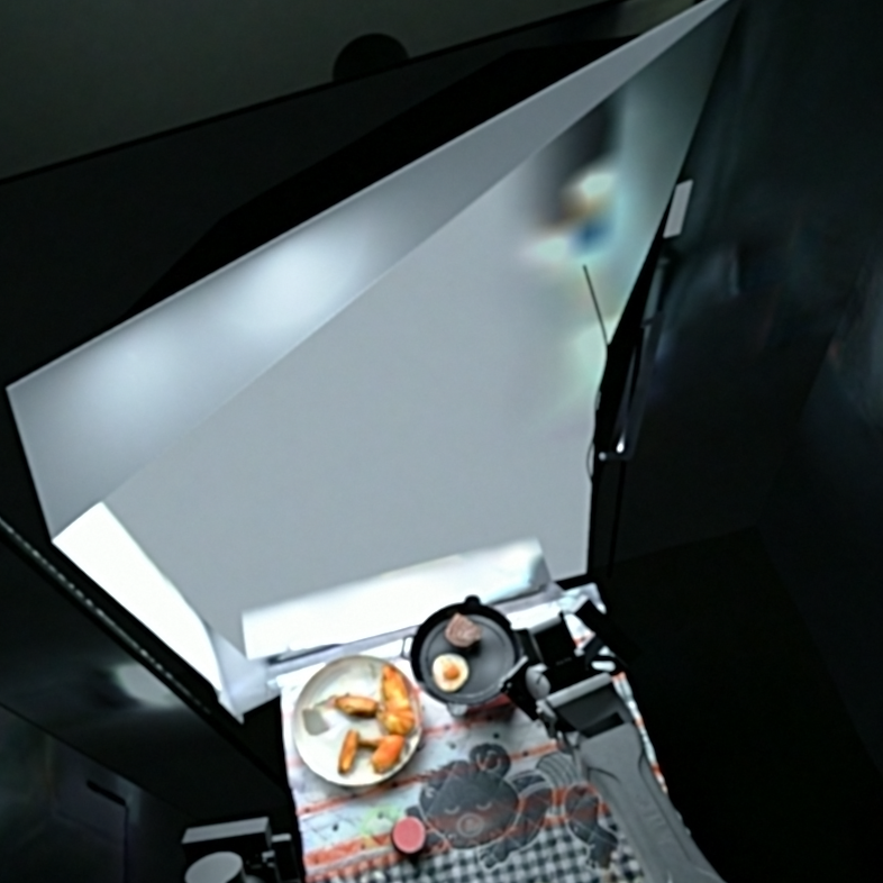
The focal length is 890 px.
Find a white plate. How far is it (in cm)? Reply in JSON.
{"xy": [316, 709], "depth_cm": 133.7}
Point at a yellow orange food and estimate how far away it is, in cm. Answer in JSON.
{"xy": [398, 698], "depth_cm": 130.1}
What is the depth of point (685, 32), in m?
0.73
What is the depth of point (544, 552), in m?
1.51
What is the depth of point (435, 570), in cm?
144.9
